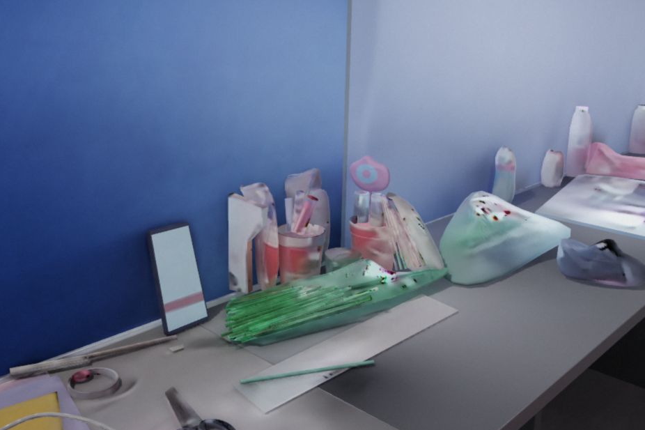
camera depth of the phone at (179, 288): 100.2 cm
length estimate for the phone at (179, 288): 16.0 cm
range to the wooden stick at (76, 359): 89.1 cm
